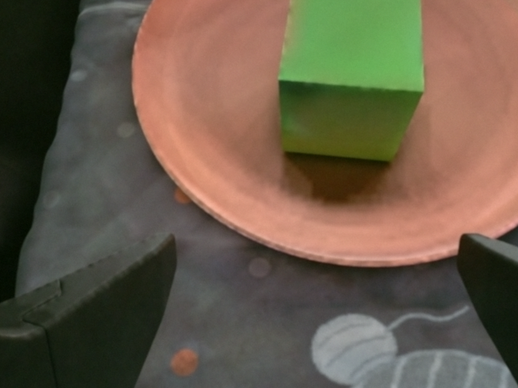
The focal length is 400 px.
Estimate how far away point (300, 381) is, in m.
0.144
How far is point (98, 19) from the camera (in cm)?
22.6
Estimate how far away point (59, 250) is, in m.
0.168
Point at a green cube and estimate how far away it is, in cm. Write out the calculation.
Location: (368, 115)
Edges: (280, 67), (423, 76)
Apparent size = √((423 − 280)² + (76 − 67)²) = 143 px
Physical size ≈ 4.9 cm
Depth = focal length × physical size ÷ apparent size = 400 × 4.9 ÷ 143 = 13.7 cm
